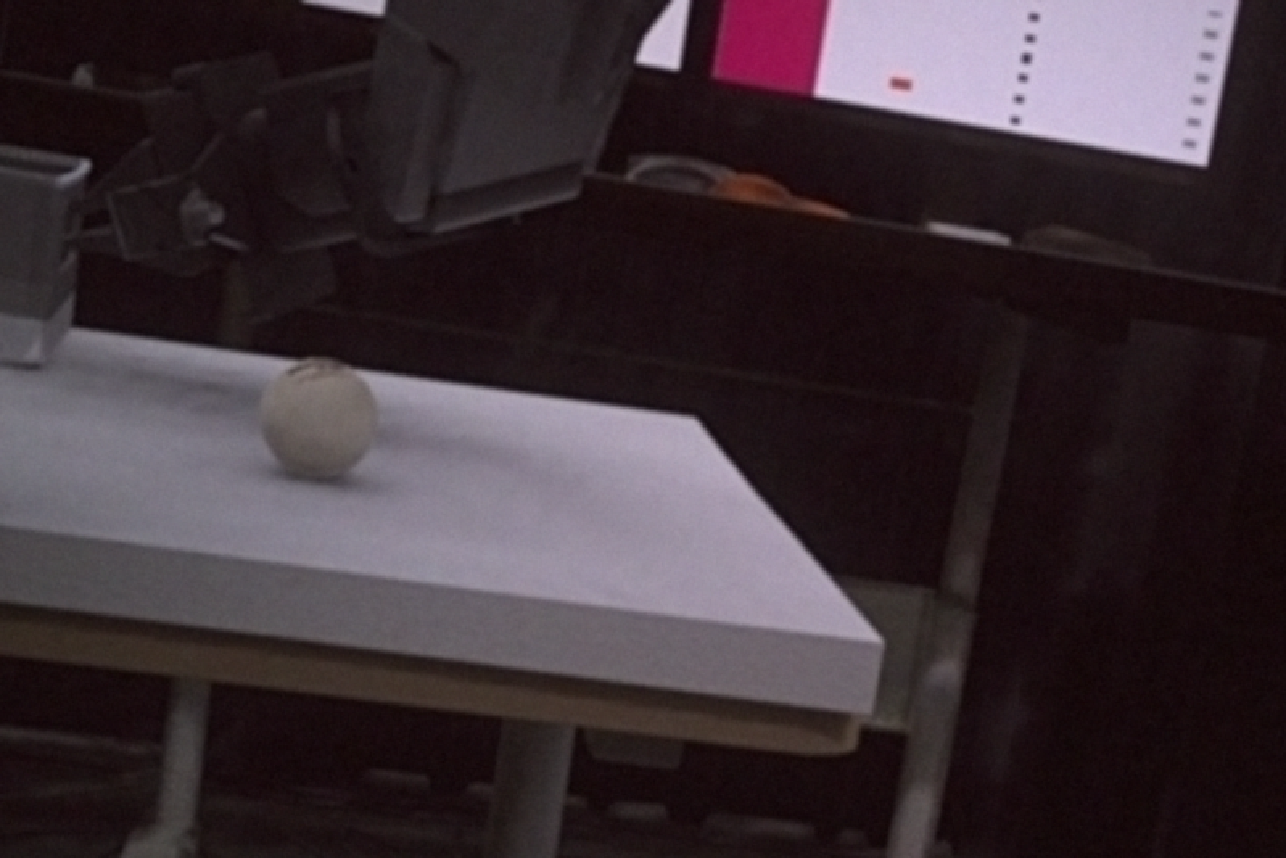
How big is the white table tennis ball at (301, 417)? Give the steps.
Real span ≈ 3.9 cm
Edges: (259, 417), (378, 417)
Apparent span = 378 − 259 = 119 px
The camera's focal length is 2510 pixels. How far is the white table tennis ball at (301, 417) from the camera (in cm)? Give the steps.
Distance from the camera = focal length × real span ÷ apparent span = 2510 × 3.9 ÷ 119 = 82.3 cm
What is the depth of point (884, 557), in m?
2.981
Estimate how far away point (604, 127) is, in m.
0.899
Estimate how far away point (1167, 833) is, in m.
2.427
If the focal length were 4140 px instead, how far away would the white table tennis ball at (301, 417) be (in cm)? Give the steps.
Distance from the camera = focal length × real span ÷ apparent span = 4140 × 3.9 ÷ 119 = 135.7 cm
